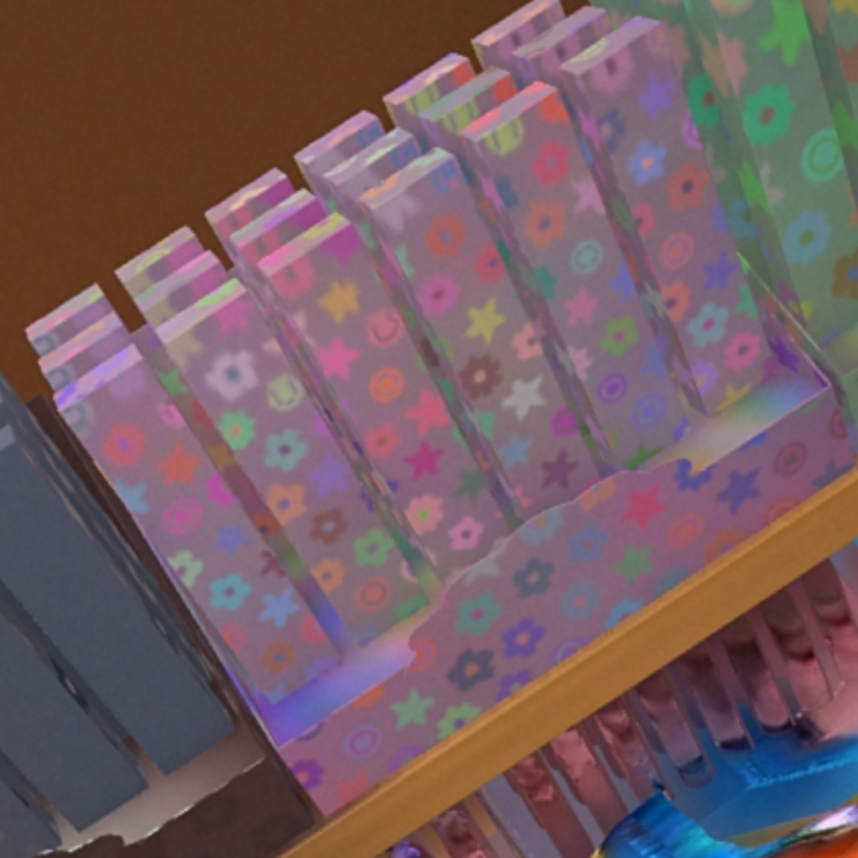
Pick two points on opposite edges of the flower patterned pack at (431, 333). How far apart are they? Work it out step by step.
Real size ≈ 17.4 cm
Opposite edges: (236, 460), (706, 156)
Size in pixels = √((706 − 236)² + (460 − 156)²) = 560 px
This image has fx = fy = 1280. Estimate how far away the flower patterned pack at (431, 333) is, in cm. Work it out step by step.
Distance = focal length × real size ÷ size in pixels = 1280 × 17.4 ÷ 560 = 39.8 cm
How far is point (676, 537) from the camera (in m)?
0.432
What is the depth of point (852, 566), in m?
0.594
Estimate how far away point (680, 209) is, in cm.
40.3
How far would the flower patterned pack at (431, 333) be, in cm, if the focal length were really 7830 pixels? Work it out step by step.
Distance = focal length × real size ÷ size in pixels = 7830 × 17.4 ÷ 560 = 243.3 cm
